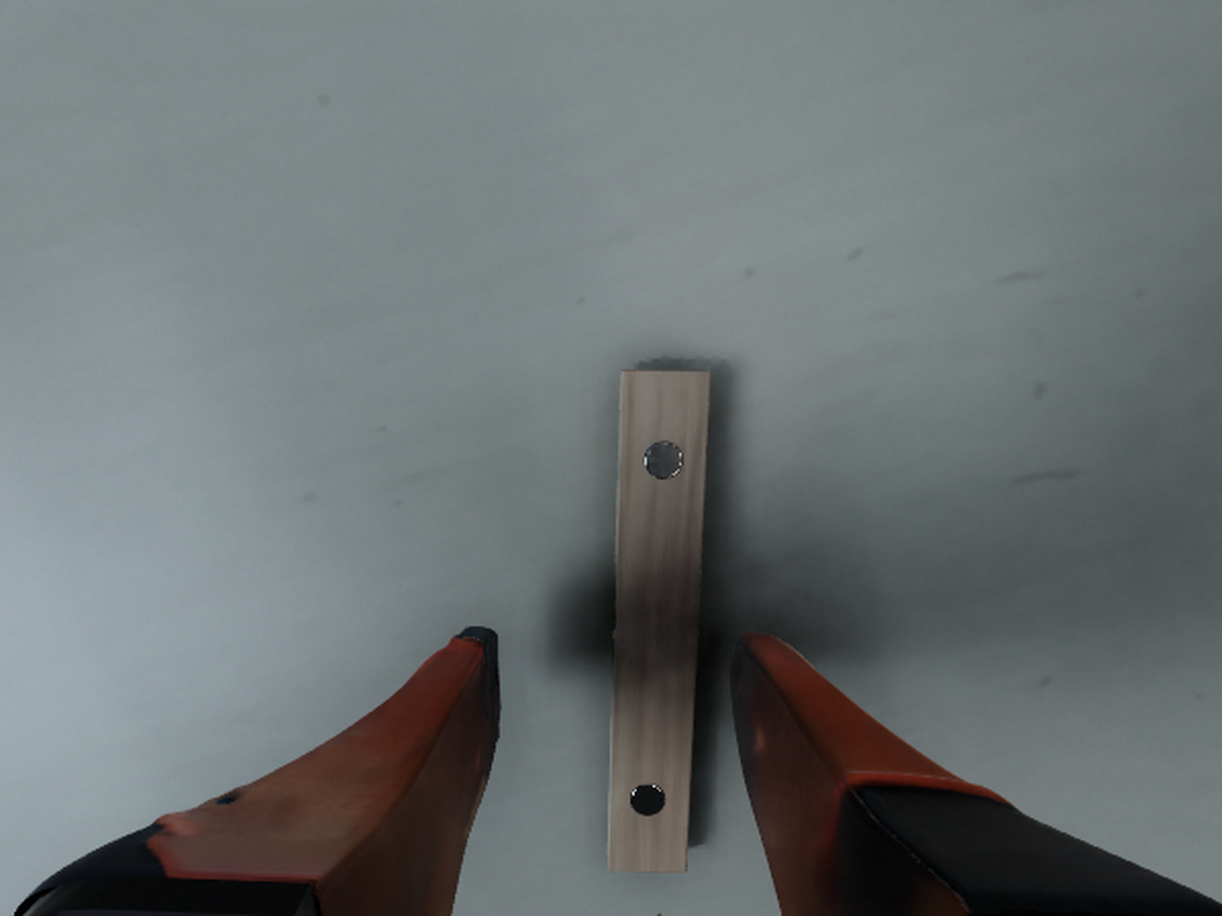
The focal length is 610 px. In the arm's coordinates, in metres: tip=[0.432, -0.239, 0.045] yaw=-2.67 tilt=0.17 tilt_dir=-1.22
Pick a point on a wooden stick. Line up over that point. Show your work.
Wooden stick: at (666, 594)
Going straight down, the gripper lands at: (623, 650)
Gap right in the picture ≈ 0.009 m
Gap up in the picture ≈ 0.012 m
Picture right, in the arm's axes = (cos(yaw), sin(yaw)) = (cos(-2.67), sin(-2.67)) = (-0.891, -0.454)
Picture up, in the arm's axes = (-sin(yaw), cos(yaw)) = (0.454, -0.891)
Move = gap right · picture right + gap up · picture up = 0.009 · (-0.891, -0.454) + 0.012 · (0.454, -0.891) = (-0.003, -0.015) m
New position = tip + move = (0.432, -0.239) + (-0.003, -0.015) = (0.429, -0.254) m
Length of the move = √((-0.003)² + (-0.015)²) = 0.015 m
Lined up already (within 0.02 m)? 0.015 < 0.02, so yes
